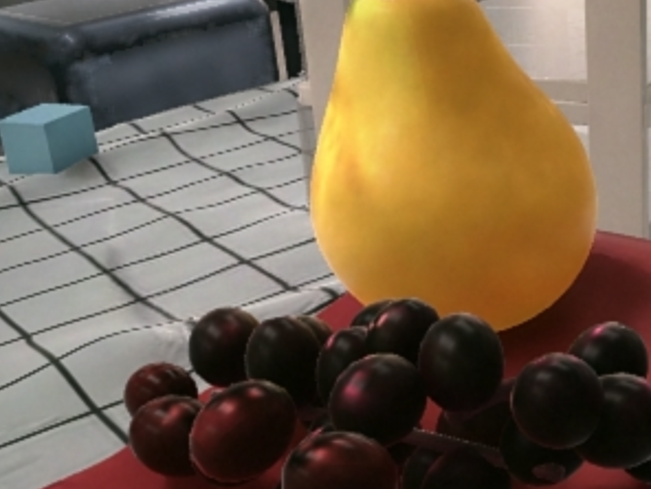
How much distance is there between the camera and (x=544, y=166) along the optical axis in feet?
0.886

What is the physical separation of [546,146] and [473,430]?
3.35 inches

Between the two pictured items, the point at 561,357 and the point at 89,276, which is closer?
the point at 561,357

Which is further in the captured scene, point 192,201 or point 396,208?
point 192,201

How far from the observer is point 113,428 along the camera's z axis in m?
0.372

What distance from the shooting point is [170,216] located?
546 millimetres

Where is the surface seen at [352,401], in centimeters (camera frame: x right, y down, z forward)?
(0.5, 2.7, 19.2)

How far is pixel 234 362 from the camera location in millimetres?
244

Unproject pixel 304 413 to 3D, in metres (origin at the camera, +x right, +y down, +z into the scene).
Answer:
(-0.004, 0.034, 0.232)

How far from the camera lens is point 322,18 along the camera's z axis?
457mm

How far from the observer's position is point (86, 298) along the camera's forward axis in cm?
47.3

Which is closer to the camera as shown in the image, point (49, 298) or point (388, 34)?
point (388, 34)

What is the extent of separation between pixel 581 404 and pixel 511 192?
93 mm

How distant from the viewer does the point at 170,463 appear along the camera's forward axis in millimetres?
233

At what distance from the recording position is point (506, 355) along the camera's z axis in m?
0.274

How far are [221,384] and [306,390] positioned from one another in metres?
0.026

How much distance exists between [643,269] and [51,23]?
0.739m
